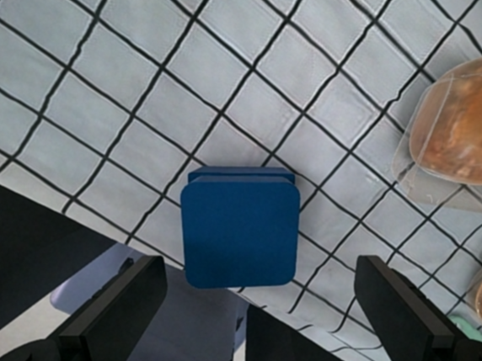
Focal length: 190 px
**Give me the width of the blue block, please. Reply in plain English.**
I'd put it at 0.060m.

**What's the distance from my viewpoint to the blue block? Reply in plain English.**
0.099m or so.

